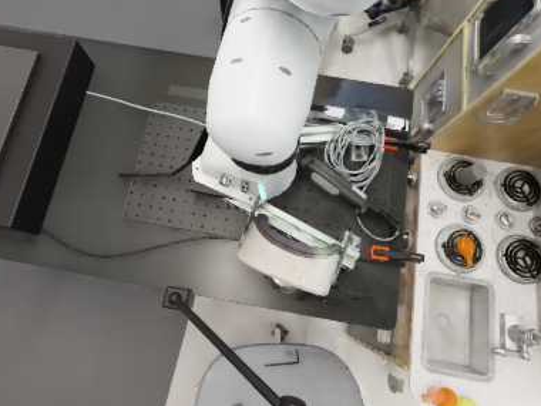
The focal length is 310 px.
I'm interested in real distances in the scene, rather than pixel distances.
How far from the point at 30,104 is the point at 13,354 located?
113.9 centimetres

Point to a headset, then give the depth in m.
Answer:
(264,254), 0.523 m

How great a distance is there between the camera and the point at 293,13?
11.84 inches

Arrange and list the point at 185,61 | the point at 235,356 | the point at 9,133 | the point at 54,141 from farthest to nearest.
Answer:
the point at 185,61
the point at 54,141
the point at 9,133
the point at 235,356

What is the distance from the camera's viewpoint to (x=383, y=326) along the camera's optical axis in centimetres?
65.2

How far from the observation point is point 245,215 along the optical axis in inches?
27.21

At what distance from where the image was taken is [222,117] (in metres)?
0.286

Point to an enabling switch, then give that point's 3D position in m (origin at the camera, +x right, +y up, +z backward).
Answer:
(306,163), at (0.079, 0.086, -0.682)

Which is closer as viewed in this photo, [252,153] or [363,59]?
[252,153]

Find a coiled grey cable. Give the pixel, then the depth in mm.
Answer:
(376, 167), 710 mm

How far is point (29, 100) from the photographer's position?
65.9 centimetres

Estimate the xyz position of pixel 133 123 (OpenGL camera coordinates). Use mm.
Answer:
(-339, 195, -752)

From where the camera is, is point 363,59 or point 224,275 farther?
point 363,59

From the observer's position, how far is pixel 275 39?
0.954ft

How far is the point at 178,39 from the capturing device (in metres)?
1.662

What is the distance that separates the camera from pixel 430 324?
0.862 metres

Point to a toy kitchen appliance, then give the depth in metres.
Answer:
[493,43], 0.708 metres

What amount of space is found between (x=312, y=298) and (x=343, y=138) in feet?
1.173

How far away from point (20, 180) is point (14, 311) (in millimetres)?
1001

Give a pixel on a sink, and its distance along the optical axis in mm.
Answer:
[444,309], 875 mm

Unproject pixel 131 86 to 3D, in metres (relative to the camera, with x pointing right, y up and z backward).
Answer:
(-0.353, 0.295, -0.779)

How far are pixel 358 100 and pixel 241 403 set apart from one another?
0.849 m
